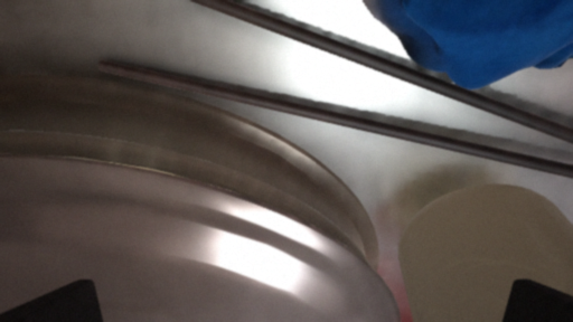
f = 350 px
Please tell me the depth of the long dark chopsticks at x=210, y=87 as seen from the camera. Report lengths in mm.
178 millimeters
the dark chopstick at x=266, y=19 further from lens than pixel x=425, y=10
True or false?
True
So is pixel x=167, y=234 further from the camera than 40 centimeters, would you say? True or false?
False
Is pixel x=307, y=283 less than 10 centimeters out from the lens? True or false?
False
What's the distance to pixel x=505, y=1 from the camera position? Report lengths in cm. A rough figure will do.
12 centimeters
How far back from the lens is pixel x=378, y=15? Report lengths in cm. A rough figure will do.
14 centimeters
